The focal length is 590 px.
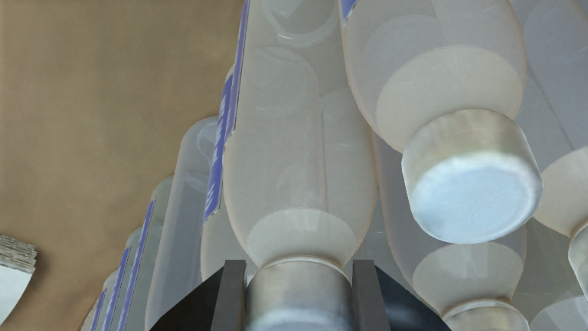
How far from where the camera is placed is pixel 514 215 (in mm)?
145

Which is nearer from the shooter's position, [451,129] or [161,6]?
[451,129]

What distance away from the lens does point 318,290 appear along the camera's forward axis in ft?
0.53

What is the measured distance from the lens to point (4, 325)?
550 millimetres

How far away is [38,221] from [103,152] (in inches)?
3.80

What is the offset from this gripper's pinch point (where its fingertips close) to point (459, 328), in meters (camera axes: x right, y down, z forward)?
(0.055, 0.015, 0.020)

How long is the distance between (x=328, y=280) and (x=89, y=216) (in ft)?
1.07

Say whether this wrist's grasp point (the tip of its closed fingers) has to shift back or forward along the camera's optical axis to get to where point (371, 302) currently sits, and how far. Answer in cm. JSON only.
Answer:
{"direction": "back", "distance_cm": 2.5}

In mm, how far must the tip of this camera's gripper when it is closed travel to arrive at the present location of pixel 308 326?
21

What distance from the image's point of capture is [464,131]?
13.9 centimetres

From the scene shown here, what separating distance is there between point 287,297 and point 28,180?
1.059 feet

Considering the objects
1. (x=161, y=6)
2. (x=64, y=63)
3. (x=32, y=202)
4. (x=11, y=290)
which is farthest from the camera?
(x=11, y=290)

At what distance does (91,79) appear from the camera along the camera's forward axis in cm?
36.2

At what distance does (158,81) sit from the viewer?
36.3 centimetres

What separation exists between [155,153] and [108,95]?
0.177 ft

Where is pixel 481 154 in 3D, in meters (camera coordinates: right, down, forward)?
(0.043, -0.003, 0.134)

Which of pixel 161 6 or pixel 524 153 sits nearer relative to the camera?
pixel 524 153

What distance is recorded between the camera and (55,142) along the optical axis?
0.40 m

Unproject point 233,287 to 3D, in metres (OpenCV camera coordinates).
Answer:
(-0.016, 0.033, 0.161)

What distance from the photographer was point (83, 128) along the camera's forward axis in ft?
1.27

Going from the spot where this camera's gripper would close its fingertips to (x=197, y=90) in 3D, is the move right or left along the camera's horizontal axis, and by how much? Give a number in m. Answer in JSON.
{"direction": "left", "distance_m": 0.062}

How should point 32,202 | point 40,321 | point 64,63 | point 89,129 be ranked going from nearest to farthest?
point 64,63 < point 89,129 < point 32,202 < point 40,321

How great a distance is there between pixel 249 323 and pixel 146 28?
225mm

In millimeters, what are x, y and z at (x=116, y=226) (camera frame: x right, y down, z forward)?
(-137, 47, 455)

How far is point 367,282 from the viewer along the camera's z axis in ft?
0.54

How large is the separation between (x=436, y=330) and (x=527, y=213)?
3.7 cm

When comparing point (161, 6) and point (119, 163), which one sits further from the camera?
point (119, 163)
